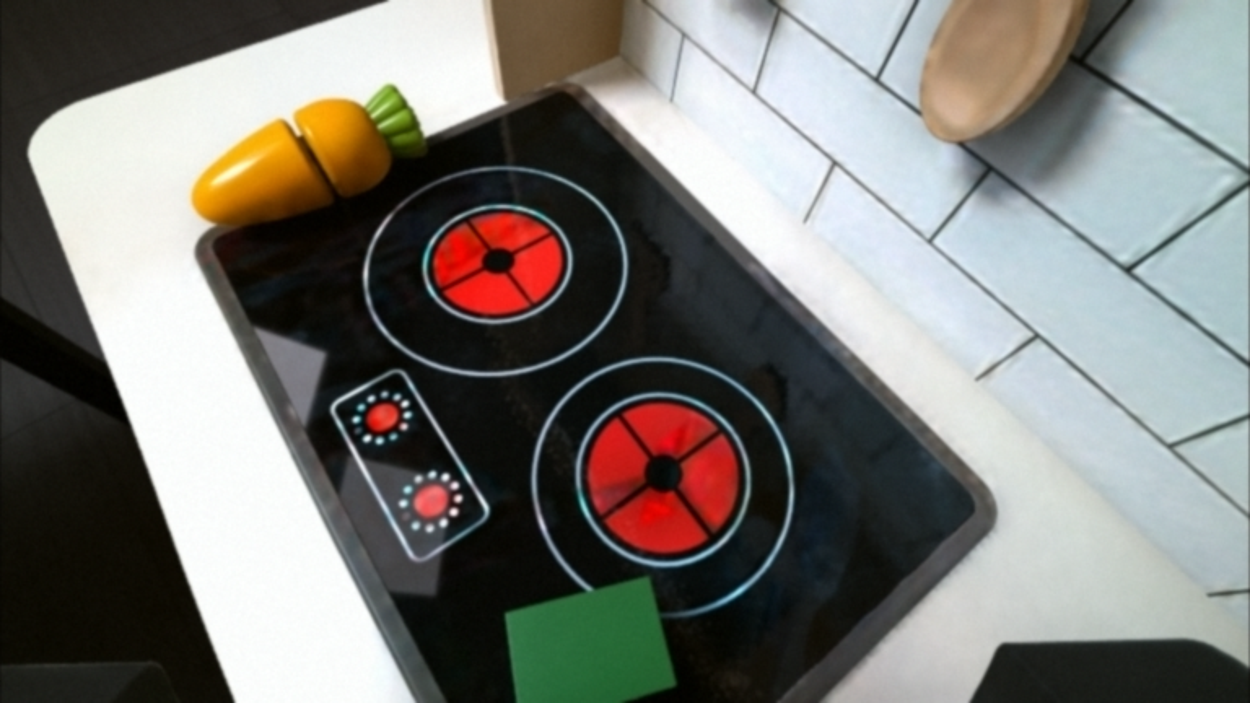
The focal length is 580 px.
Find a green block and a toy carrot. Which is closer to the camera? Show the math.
Green block: at (612, 640), depth ≈ 14.4 cm
Toy carrot: at (262, 178), depth ≈ 22.2 cm
Depths: 14.4 < 22.2
Closer to the camera: green block
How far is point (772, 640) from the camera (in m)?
0.18
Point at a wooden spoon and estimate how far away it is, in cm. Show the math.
Position in the image: (992, 80)
Opposite edges: (921, 71), (1057, 71)
Size in pixels = 1057 - 921 = 136 px
Physical size ≈ 3.6 cm
Depth = focal length · physical size / size in pixels = 580 · 3.6 / 136 = 15.4 cm
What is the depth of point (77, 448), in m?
0.76
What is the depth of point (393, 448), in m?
0.20
